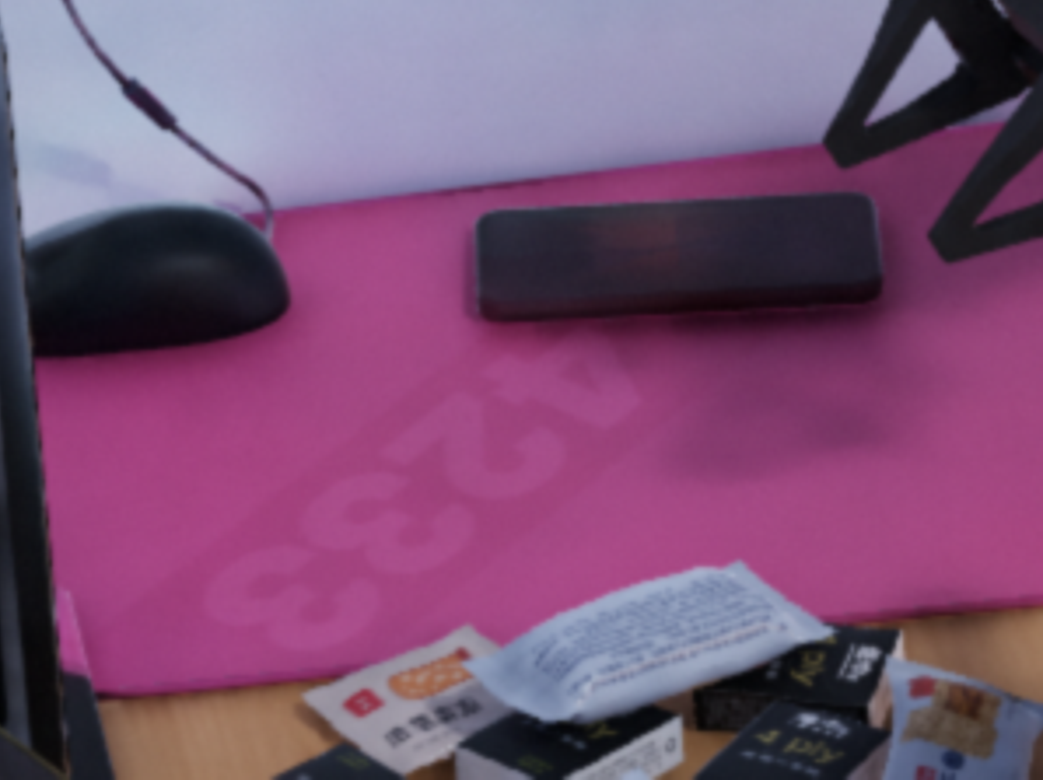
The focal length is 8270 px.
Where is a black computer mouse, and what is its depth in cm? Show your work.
Position in the image: (236, 274)
Opposite edges: (150, 199), (164, 349)
Span in pixels = √((164 - 150)² + (349 - 199)²) = 151 px
Physical span ≈ 5.9 cm
Distance from the camera = focal length × physical span / span in pixels = 8270 × 5.9 / 151 = 323.1 cm
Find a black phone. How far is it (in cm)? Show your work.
Position in the image: (838, 264)
Opposite edges: (476, 268), (881, 247)
Span in pixels = √((881 - 476)² + (268 - 247)²) = 406 px
Physical span ≈ 15.4 cm
Distance from the camera = focal length × physical span / span in pixels = 8270 × 15.4 / 406 = 313.7 cm
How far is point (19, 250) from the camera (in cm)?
244.1
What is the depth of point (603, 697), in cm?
281.3
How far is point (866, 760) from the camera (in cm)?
280.3
